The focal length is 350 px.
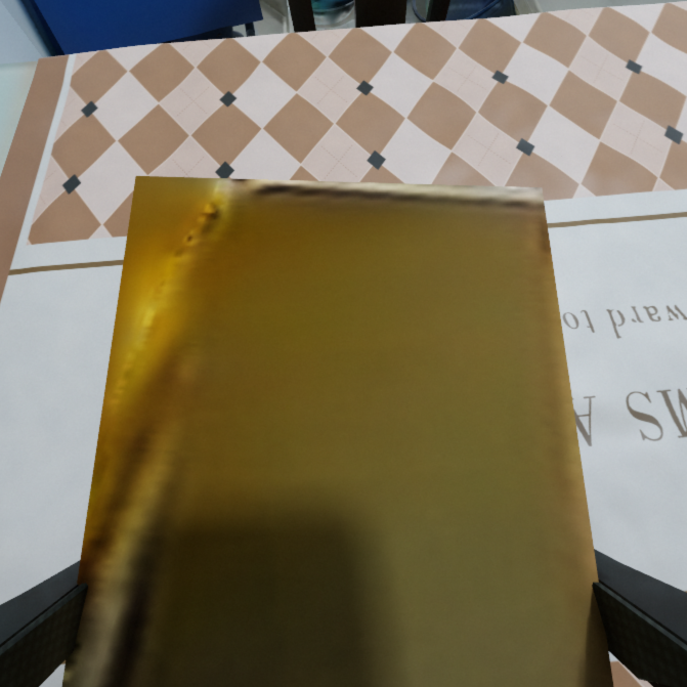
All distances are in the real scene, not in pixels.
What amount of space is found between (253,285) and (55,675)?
230 mm

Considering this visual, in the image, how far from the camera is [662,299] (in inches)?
9.17

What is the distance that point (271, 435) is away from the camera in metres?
0.067

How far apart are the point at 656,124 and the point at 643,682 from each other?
380mm

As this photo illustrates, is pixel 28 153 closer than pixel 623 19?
Yes

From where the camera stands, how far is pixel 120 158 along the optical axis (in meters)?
0.282

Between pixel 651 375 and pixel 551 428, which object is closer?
pixel 551 428

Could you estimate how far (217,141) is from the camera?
0.288 meters

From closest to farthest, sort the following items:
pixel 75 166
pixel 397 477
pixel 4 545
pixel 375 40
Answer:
1. pixel 397 477
2. pixel 4 545
3. pixel 75 166
4. pixel 375 40

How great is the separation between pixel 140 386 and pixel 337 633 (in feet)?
0.187

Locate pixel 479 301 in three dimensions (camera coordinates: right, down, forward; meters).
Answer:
(0.029, -0.009, 0.075)

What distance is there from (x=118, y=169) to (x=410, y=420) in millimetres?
325

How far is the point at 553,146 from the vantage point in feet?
0.919

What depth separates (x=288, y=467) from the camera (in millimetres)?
64

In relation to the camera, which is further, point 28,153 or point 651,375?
point 28,153

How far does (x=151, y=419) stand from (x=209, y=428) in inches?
0.48

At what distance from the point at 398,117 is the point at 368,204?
0.263 metres

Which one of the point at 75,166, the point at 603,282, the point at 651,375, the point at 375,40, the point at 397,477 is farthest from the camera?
the point at 375,40

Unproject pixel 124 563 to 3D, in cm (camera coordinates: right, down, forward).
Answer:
(-3.7, 3.8, 5.9)

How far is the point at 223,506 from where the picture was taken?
0.062m

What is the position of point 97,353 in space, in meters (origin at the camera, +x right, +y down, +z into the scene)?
(-0.159, 0.007, 0.225)

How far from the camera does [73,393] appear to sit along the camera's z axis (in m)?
0.216

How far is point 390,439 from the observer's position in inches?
2.57
